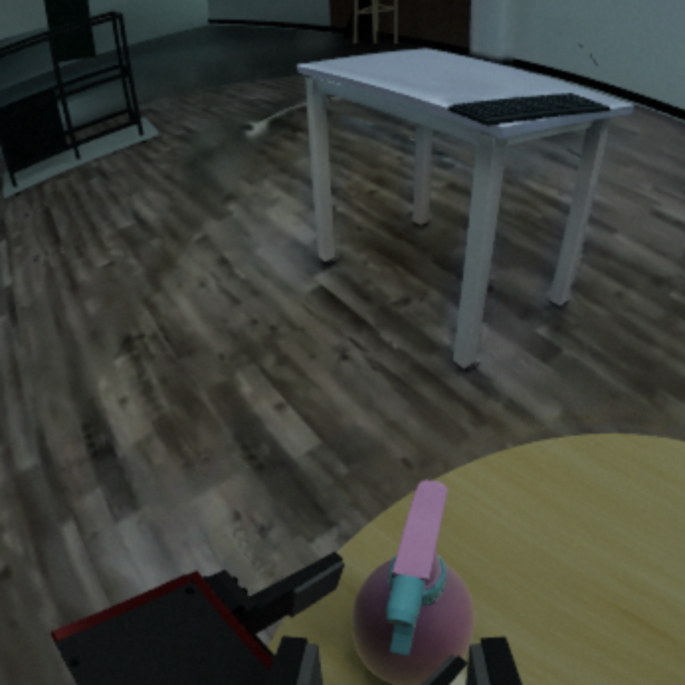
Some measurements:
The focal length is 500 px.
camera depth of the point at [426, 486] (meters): 0.228
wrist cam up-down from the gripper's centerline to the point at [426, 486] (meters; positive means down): -0.007
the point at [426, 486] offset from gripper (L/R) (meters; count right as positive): +0.014
